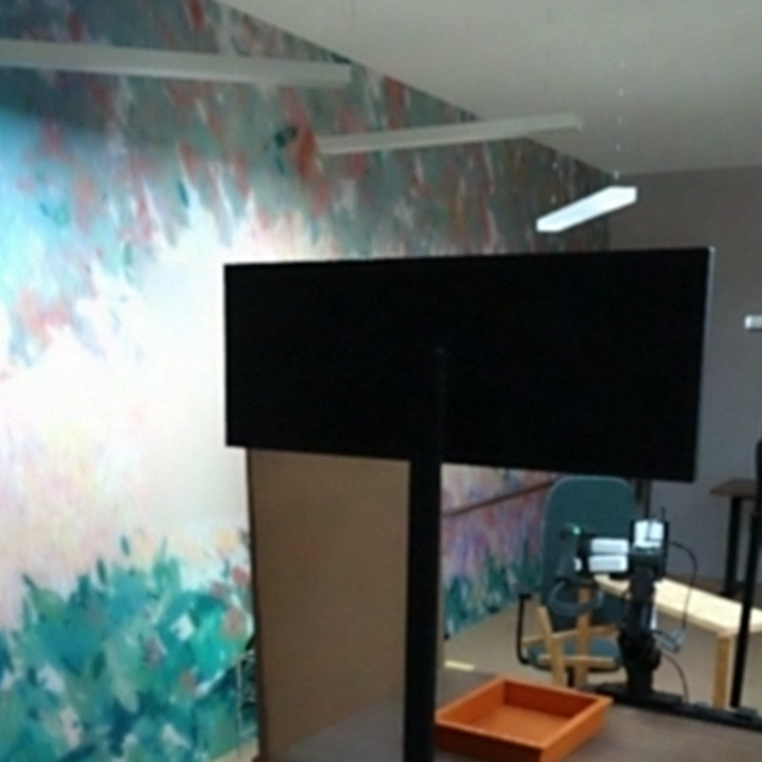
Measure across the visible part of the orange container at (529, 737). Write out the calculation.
Actual size ~ 32.8 cm
Edges: (439, 709), (587, 739)
Size in pixels = sqrt((587 - 439)**2 + (739 - 709)**2) = 151 px
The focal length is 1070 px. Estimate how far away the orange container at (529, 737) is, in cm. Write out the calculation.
Depth = focal length * actual size / size in pixels = 1070 * 32.8 / 151 = 232.4 cm
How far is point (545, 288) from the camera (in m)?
1.658
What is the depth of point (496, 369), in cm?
172.1
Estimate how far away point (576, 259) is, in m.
1.627
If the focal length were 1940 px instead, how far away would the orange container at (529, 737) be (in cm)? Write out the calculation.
Depth = focal length * actual size / size in pixels = 1940 * 32.8 / 151 = 421.4 cm
